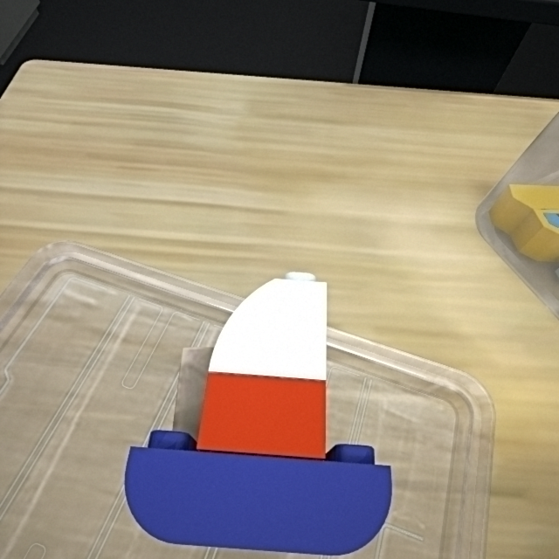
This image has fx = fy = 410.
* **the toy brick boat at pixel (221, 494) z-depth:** 94 mm
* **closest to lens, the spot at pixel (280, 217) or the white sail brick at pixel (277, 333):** the white sail brick at pixel (277, 333)
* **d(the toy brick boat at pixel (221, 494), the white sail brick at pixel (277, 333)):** 43 mm
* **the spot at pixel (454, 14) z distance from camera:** 677 mm
